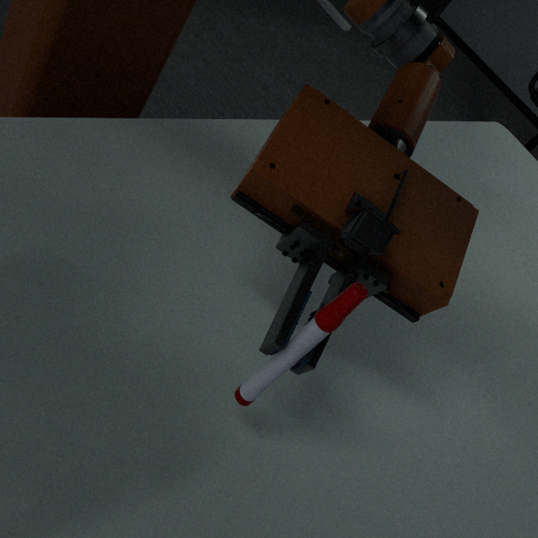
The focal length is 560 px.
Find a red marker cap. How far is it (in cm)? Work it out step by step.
Position in the image: (332, 310)
Endpoints: (319, 328), (362, 284)
Span in the image = sqrt((362 - 319)^2 + (328 - 284)^2) = 62 px
Actual span ≈ 3.4 cm
Distance = focal length * actual span / span in the image = 560 * 3.4 / 62 = 30.7 cm
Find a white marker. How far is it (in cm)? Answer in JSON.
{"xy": [307, 335], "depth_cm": 30.9}
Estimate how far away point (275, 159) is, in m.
0.351
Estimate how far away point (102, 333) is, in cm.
38.9
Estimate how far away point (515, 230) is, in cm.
93.2
